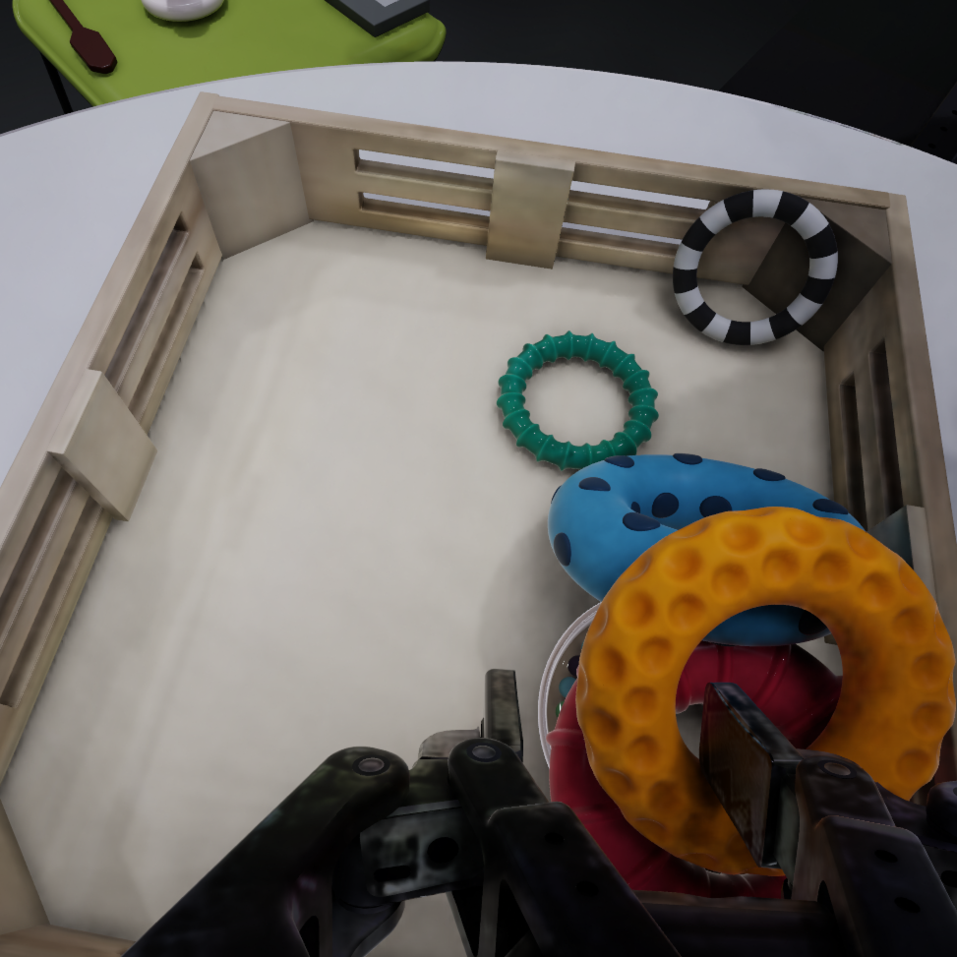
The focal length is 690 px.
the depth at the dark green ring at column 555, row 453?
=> 261 millimetres
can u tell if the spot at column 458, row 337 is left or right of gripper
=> Left
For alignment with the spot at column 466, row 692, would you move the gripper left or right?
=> Left
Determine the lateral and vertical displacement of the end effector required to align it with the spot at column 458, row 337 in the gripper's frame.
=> Left by 39 millimetres, up by 98 millimetres
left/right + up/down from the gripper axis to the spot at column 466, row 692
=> Left by 34 millimetres, down by 25 millimetres
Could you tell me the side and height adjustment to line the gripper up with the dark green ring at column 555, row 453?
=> Left by 2 millimetres, up by 52 millimetres
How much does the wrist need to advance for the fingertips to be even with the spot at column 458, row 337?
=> 146 millimetres
